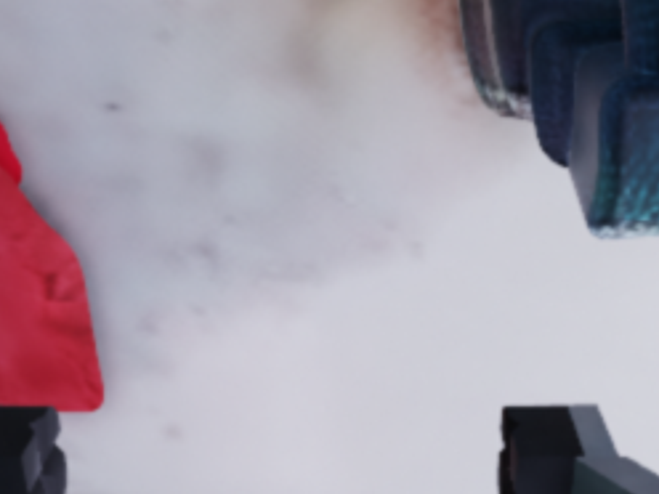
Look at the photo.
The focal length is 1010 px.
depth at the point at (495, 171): 0.42 m
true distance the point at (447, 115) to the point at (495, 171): 0.03 m
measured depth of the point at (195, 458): 0.48 m
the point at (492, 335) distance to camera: 0.45 m
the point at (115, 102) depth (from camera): 0.42 m
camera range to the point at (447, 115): 0.41 m
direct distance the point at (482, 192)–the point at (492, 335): 0.07 m
